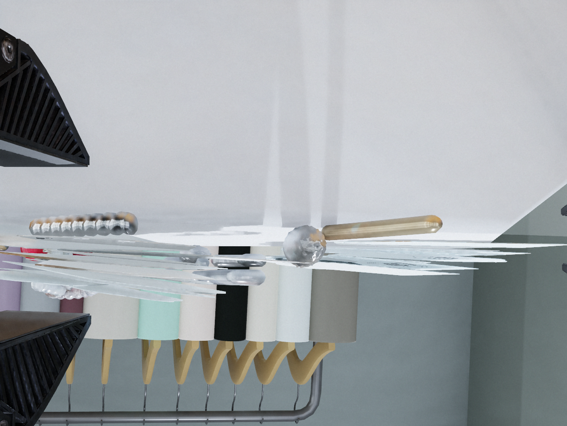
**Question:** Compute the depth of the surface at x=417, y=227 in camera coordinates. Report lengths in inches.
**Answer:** 9.0 in

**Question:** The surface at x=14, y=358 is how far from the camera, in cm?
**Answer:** 15.2 cm

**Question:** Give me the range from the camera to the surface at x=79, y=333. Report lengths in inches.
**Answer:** 7.3 in

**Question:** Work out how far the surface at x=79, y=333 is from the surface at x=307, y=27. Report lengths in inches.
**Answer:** 5.9 in

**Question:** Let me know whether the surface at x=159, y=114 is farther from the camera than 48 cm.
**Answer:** no

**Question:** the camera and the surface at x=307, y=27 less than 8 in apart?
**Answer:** no

